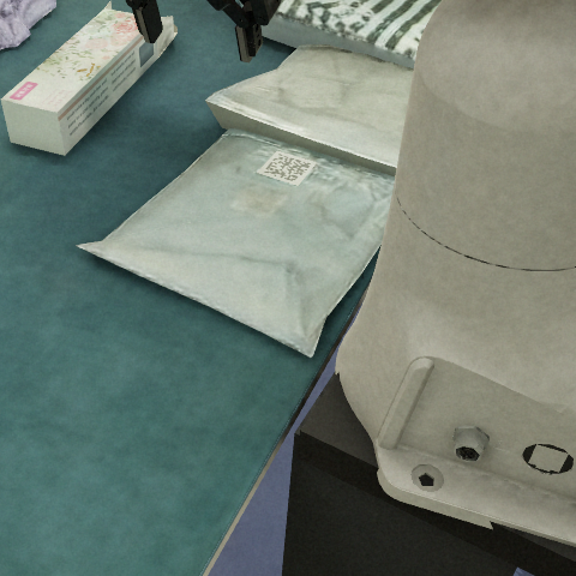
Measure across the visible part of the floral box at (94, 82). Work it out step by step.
True span ≈ 7.1 cm
Opposite edges: (60, 48), (115, 103)
Span in the image = √((115 - 60)² + (103 - 48)²) = 78 px
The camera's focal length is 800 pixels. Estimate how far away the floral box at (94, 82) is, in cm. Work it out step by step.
Depth = focal length × true span / span in the image = 800 × 7.1 / 78 = 72.8 cm
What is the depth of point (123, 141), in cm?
71.3
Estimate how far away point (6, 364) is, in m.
0.53
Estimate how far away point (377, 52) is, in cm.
76.1
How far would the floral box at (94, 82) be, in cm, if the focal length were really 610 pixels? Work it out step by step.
Depth = focal length × true span / span in the image = 610 × 7.1 / 78 = 55.5 cm
